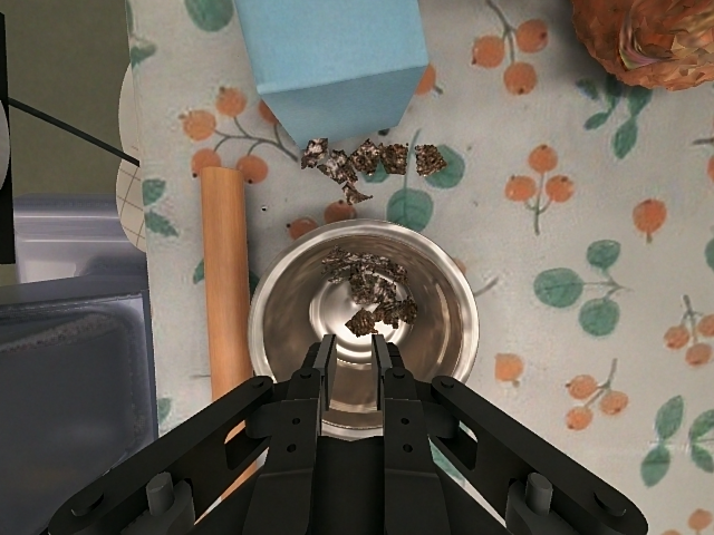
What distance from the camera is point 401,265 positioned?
17.2cm

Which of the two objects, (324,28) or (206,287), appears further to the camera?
(206,287)

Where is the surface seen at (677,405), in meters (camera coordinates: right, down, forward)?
(0.255, 0.109, 0.200)

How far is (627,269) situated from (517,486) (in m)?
0.208

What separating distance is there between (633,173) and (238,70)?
0.288m

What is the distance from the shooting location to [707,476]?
0.207m

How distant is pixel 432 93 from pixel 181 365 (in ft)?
0.889

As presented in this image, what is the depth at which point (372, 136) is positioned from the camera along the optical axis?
0.178 m

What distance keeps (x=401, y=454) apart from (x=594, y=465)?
0.255 meters

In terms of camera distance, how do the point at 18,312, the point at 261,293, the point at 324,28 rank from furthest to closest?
the point at 18,312 → the point at 261,293 → the point at 324,28

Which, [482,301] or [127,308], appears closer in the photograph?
[482,301]

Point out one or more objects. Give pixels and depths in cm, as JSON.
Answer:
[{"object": "dark brown chunk", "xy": [403, 313], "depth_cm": 18.1}]

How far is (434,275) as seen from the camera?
15.2cm

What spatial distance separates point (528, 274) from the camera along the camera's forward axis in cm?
18.8

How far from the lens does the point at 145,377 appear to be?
357 millimetres

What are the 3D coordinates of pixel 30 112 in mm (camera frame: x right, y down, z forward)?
(-339, -162, 262)

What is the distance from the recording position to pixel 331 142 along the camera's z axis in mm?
177

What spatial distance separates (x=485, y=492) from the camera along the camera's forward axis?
0.079 meters
